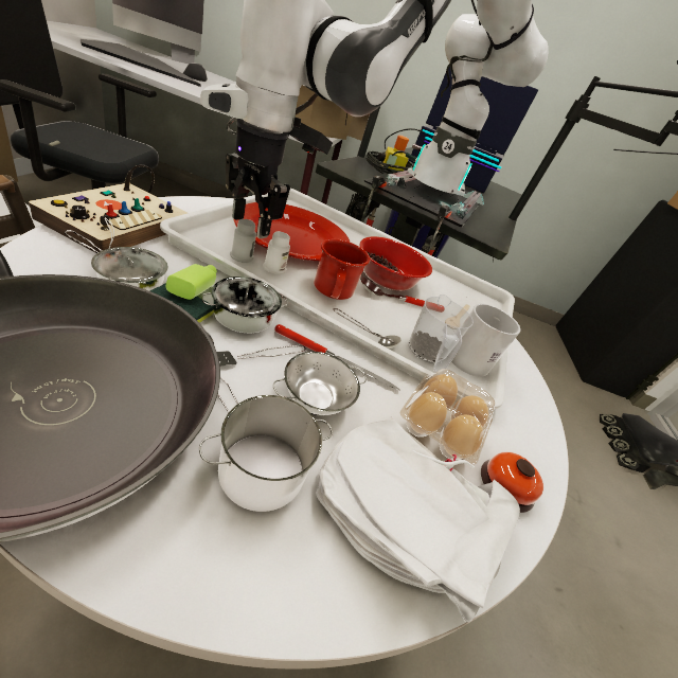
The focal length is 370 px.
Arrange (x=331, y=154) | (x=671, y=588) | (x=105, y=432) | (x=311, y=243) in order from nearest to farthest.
(x=105, y=432), (x=311, y=243), (x=671, y=588), (x=331, y=154)

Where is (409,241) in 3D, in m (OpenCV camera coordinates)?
(0.215, -0.299, 1.137)

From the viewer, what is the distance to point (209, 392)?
0.399 metres

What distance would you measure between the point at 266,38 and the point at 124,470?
0.525 m

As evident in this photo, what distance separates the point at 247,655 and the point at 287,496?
117mm

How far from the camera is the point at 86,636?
782mm

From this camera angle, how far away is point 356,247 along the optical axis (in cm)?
69.6

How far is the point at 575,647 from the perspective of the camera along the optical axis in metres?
1.053

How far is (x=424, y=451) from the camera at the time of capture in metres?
0.433

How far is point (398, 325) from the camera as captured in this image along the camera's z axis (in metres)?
0.680

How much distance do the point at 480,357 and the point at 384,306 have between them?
0.204 m

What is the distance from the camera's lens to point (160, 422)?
15.57 inches

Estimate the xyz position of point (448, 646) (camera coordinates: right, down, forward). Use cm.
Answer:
(28.3, 79.5, 96.3)

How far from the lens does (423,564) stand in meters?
0.328

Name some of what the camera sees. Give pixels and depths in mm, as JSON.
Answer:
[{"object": "white folded cloth", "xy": [451, 540], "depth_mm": 367}, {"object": "round silver cookware", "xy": [135, 264], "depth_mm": 549}, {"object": "steel pot", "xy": [260, 455], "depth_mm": 406}, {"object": "gray shaker bottle", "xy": [243, 230], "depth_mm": 655}, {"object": "round lidded cookware", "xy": [244, 289], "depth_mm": 561}]

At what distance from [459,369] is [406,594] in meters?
0.371

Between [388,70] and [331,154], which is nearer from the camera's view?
[388,70]

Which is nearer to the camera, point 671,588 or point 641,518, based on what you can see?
point 671,588
